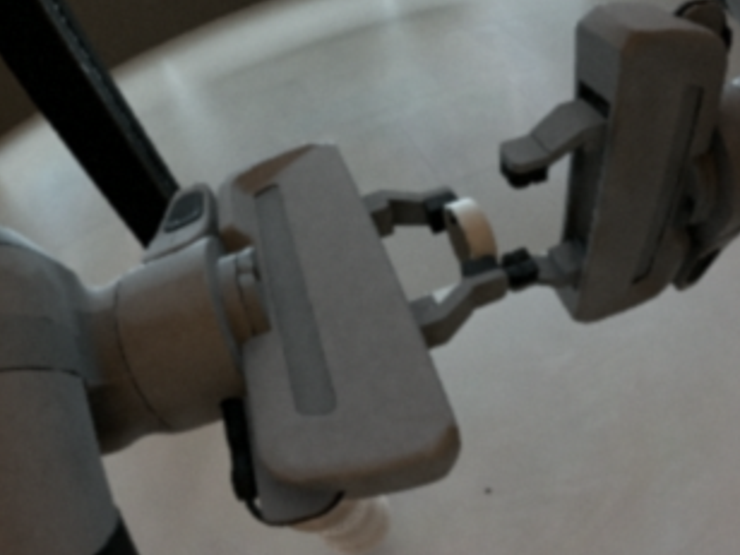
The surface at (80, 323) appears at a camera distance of 0.180 metres.
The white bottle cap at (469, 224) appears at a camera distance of 0.216 metres.
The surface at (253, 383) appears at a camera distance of 0.186 metres.
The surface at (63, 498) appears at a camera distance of 0.118 metres.
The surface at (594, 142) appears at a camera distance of 0.196 metres.
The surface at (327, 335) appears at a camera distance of 0.194 metres.
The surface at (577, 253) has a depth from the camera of 0.270 metres.
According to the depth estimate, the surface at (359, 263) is 0.214 metres from the camera.
